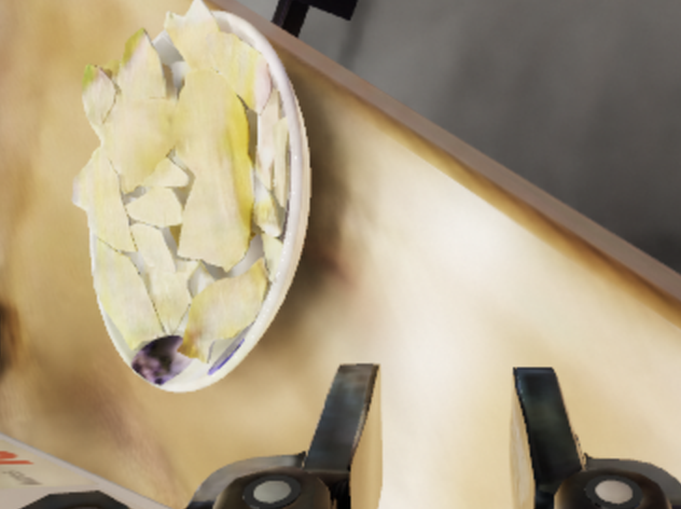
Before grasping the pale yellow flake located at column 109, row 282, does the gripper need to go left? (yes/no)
yes

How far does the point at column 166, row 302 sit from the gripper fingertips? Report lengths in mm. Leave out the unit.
192

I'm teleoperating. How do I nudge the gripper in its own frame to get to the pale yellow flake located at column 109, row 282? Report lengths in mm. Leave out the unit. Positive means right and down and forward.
[-135, 29, 179]

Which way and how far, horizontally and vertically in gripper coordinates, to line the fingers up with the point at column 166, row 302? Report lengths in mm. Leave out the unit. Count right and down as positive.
[-105, 31]

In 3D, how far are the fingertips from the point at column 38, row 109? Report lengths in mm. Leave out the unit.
404

